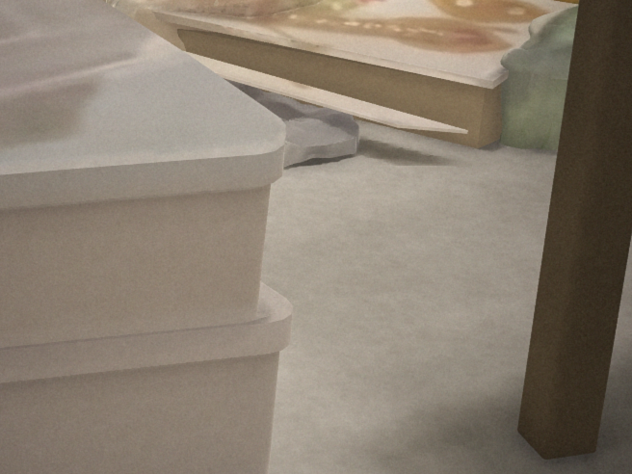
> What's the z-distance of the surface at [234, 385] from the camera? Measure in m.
About 0.398 meters.
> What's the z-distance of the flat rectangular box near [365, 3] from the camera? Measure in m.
About 1.108 meters.
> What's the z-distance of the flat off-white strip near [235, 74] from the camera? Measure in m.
About 1.053 meters.
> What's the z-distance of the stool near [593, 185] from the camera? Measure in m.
About 0.709 meters.
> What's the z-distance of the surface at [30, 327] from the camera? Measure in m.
About 0.370 meters.
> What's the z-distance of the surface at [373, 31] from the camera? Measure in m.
About 1.078 meters.
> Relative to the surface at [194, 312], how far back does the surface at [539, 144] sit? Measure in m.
About 0.675 meters.
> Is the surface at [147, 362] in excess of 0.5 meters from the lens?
No.
